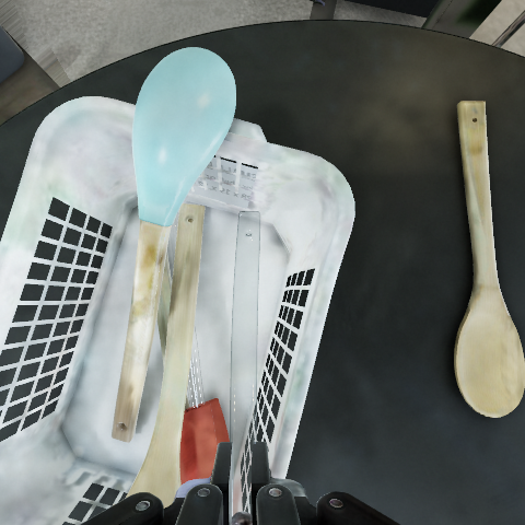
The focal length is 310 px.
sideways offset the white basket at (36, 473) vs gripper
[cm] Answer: 16.1 cm to the left
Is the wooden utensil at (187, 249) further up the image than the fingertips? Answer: yes
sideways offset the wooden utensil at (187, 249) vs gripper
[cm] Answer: 5.0 cm to the left
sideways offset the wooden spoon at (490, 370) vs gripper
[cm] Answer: 22.4 cm to the right
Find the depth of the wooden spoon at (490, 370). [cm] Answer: ~28.1 cm
